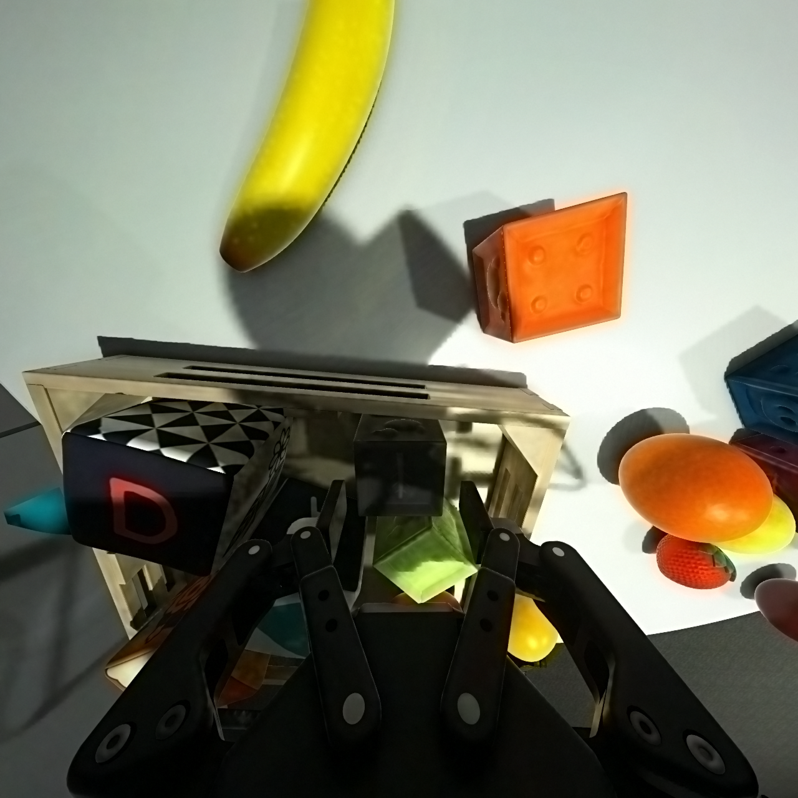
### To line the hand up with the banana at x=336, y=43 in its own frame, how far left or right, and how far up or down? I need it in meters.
The sideways and vertical offset from the gripper's axis to the banana at x=336, y=43 is 0.029 m left and 0.208 m up.

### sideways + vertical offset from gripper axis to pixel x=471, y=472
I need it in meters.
To line the gripper up with pixel x=471, y=472 in its own frame, it should move 0.058 m right and 0.026 m down.

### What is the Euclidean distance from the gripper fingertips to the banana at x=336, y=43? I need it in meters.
Measured at the fingertips, my distance to the banana at x=336, y=43 is 0.210 m.

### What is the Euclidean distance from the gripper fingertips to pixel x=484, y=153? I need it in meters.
Measured at the fingertips, my distance to pixel x=484, y=153 is 0.202 m.

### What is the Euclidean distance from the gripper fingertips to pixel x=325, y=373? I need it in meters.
Measured at the fingertips, my distance to pixel x=325, y=373 is 0.095 m.

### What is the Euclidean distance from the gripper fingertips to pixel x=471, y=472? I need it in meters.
Measured at the fingertips, my distance to pixel x=471, y=472 is 0.083 m.

